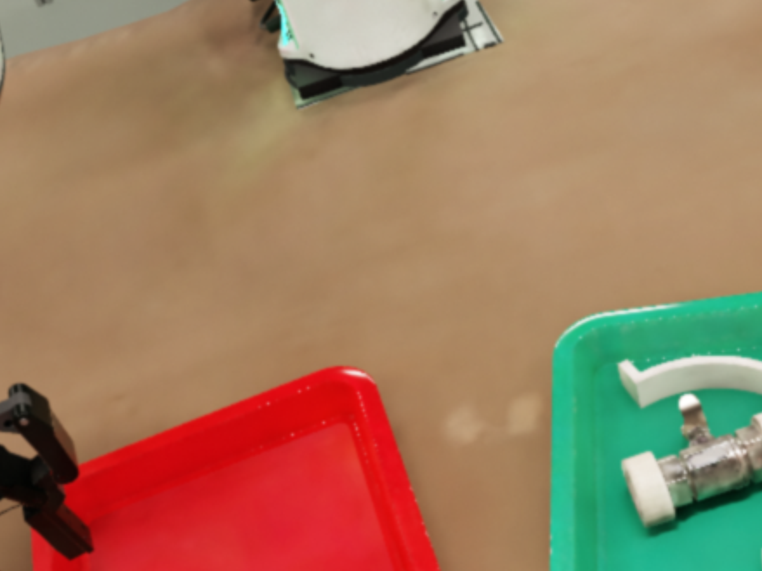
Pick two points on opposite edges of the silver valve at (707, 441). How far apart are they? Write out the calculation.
Actual span ~ 6.3 cm
Edges: (691, 394), (724, 491)
Apparent span = sqrt((724 - 691)**2 + (491 - 394)**2) = 102 px
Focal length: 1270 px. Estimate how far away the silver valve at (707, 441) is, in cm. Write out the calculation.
Depth = focal length * actual span / apparent span = 1270 * 6.3 / 102 = 78.4 cm
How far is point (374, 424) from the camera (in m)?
0.871
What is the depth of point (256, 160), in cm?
118.4
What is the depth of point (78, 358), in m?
1.065
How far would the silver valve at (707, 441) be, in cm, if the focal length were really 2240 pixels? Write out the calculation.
Depth = focal length * actual span / apparent span = 2240 * 6.3 / 102 = 138.4 cm
